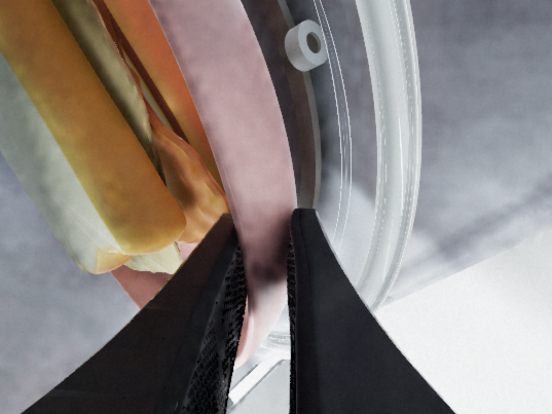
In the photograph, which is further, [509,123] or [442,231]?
[442,231]

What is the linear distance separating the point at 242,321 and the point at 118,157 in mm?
55

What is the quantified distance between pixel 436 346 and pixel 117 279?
19.3 cm

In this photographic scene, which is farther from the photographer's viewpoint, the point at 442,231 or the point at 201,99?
the point at 442,231

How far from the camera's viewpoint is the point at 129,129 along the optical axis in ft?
0.316

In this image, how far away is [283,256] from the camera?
8.4 centimetres

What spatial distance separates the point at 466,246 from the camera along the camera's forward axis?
81 millimetres

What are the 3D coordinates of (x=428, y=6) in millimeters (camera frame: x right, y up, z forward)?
(32, 42, 68)

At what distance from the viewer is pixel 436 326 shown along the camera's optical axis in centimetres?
16.2

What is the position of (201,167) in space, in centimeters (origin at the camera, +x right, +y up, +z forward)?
(-2.1, 1.1, 9.5)

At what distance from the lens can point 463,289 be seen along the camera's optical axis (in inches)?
5.58

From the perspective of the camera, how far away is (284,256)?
0.084 m

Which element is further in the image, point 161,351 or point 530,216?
point 530,216

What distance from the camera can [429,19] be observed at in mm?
69

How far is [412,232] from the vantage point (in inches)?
3.72

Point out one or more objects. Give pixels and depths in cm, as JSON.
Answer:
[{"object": "bread slice", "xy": [56, 82], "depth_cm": 9.0}]

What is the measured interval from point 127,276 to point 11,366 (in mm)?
84
